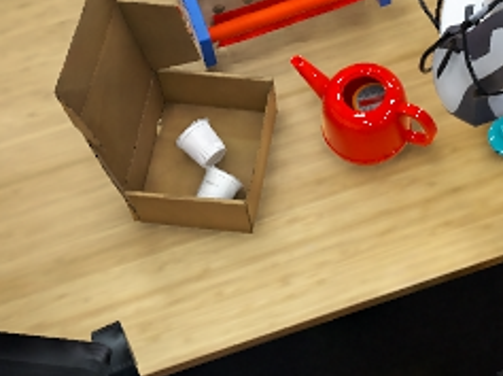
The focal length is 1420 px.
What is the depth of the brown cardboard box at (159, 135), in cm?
167.5
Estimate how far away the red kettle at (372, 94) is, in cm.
164.9
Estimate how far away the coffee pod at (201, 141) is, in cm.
175.2
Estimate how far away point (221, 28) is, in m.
1.729
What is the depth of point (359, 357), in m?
2.472
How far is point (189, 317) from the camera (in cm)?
162.5
